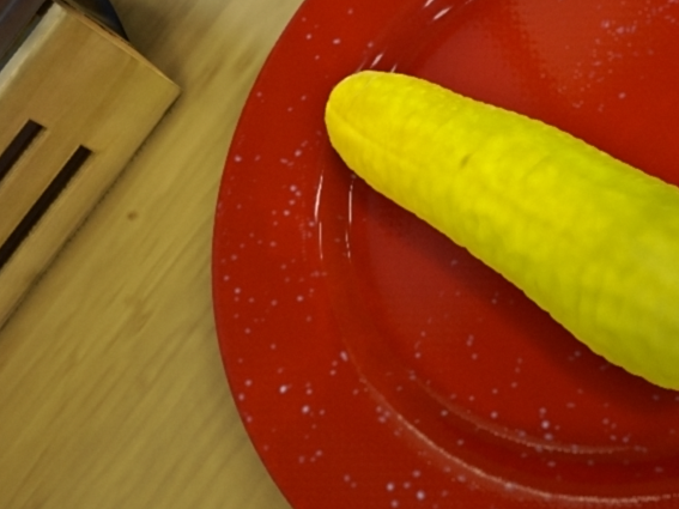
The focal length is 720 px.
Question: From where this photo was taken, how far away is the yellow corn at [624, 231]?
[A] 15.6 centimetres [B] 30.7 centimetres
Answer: [A] 15.6 centimetres

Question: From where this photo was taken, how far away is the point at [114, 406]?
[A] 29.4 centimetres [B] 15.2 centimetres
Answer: [A] 29.4 centimetres

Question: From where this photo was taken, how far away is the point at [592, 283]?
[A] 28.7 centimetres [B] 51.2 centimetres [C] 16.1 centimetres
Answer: [C] 16.1 centimetres

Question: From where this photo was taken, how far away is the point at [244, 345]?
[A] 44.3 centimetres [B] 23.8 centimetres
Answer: [B] 23.8 centimetres

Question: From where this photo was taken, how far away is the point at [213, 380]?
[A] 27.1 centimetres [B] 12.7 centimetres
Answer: [A] 27.1 centimetres

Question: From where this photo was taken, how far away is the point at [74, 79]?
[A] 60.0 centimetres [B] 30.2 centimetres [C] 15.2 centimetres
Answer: [B] 30.2 centimetres

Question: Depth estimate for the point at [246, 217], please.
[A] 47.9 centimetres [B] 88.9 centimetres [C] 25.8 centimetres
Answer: [C] 25.8 centimetres

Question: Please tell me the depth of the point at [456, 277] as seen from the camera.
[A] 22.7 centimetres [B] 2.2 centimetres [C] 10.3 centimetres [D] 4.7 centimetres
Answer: [A] 22.7 centimetres

